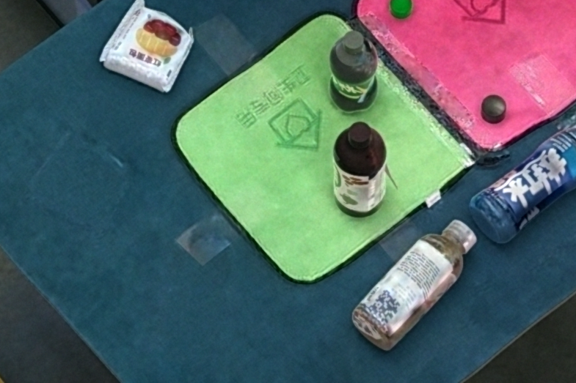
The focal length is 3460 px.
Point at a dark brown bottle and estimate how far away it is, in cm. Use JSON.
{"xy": [353, 189], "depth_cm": 433.7}
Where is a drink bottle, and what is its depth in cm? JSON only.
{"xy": [423, 288], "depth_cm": 430.3}
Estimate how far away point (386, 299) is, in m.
4.294
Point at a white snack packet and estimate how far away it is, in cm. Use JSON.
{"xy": [146, 49], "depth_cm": 450.3}
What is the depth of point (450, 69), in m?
4.511
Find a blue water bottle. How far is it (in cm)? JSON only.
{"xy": [566, 151], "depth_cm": 437.9}
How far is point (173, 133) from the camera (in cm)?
447.3
